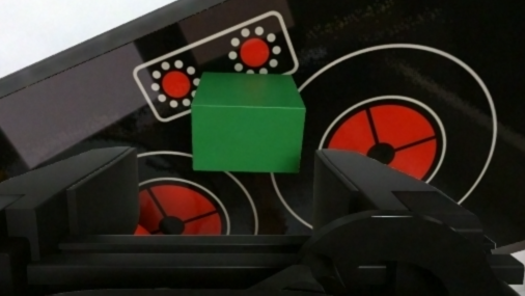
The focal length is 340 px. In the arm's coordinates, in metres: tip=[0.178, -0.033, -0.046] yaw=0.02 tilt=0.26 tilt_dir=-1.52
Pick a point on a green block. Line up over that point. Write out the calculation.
Green block: at (256, 134)
Where the gripper would land: (228, 147)
Offset right in the image ≈ 0.009 m
Offset up in the image ≈ 0.005 m
Image right, in the arm's axes = (cos(yaw), sin(yaw)) = (cos(0.02), sin(0.02)) = (1.000, 0.020)
Image up, in the arm's axes = (-sin(yaw), cos(yaw)) = (-0.020, 1.000)
Move = offset right × image right + offset up × image up = 0.009 × (1.000, 0.020) + 0.005 × (-0.020, 1.000) = (0.009, 0.005) m
Goal = tip + move = (0.178, -0.033) + (0.009, 0.005) = (0.187, -0.028) m
Length of the move = √(0.009² + 0.005²) = 0.010 m
Lined up to begin with (within 0.02 m)? 0.010 < 0.02, so yes
